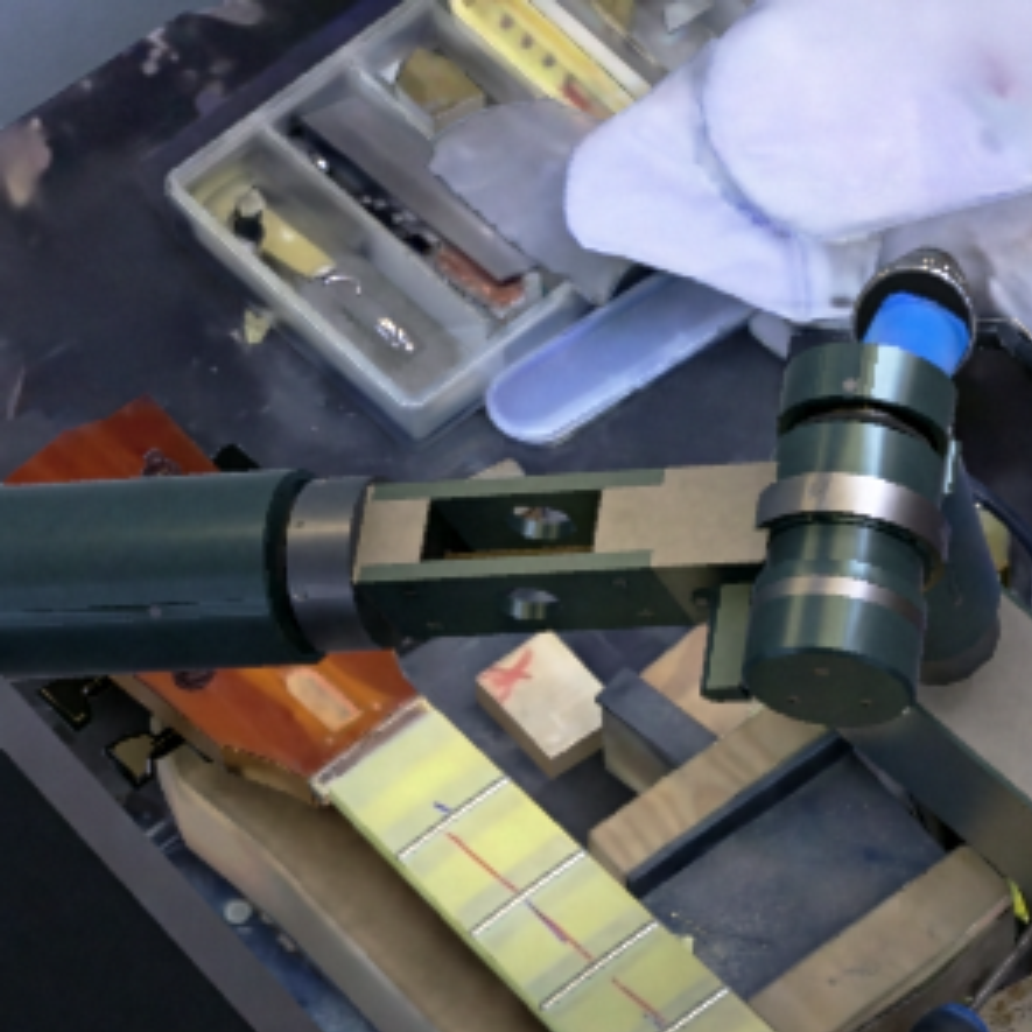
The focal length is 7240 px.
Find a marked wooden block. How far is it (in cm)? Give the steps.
Position in the image: (547, 690)
Endpoints: (507, 657), (594, 752)
Apparent size = sqrt((594 - 507)^2 + (752 - 657)^2) = 129 px
True size ≈ 4.0 cm
Distance from the camera = focal length * true size / apparent size = 7240 * 4.0 / 129 = 224.5 cm
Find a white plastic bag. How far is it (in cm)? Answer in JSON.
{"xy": [753, 127], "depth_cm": 222.1}
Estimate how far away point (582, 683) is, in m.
2.201
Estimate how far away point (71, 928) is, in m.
1.311
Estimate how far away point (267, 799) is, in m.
2.142
